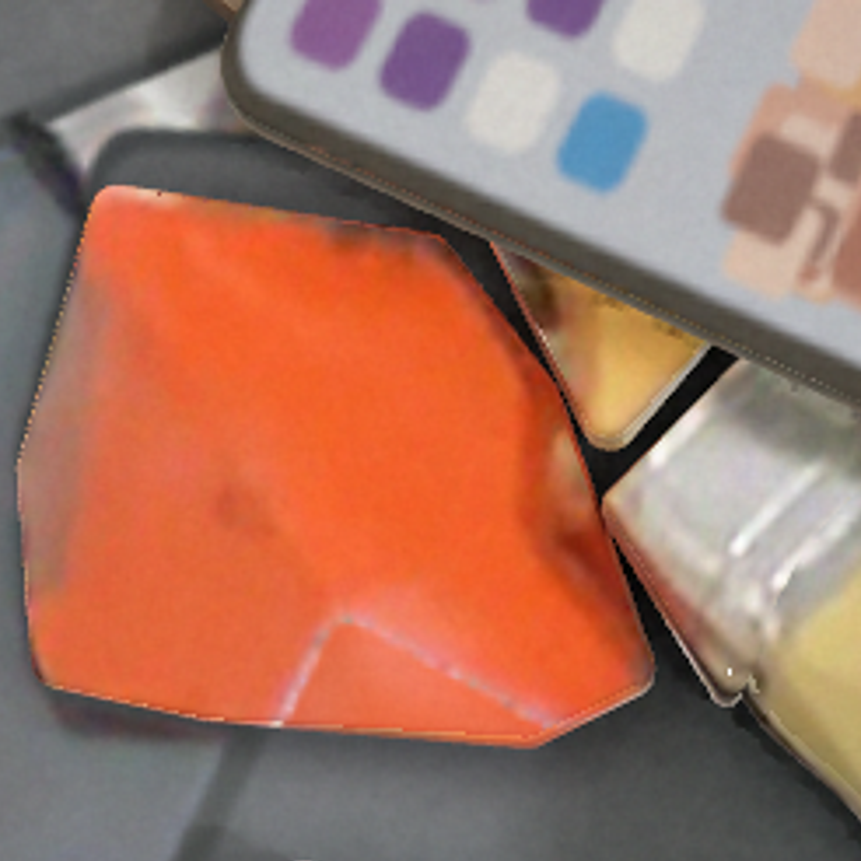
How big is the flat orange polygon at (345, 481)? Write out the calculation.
Real span ≈ 8.6 cm
Edges: (28, 432), (604, 521)
Span in the image = √((604 − 28)² + (521 − 432)²) = 583 px
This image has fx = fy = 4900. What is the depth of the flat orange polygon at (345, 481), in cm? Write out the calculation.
Distance from the camera = focal length × real span / span in the image = 4900 × 8.6 / 583 = 72.3 cm
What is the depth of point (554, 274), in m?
0.709
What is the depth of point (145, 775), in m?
0.715
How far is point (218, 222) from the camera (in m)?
0.719
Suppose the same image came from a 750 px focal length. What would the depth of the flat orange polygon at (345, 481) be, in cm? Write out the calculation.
Distance from the camera = focal length × real span / span in the image = 750 × 8.6 / 583 = 11.1 cm
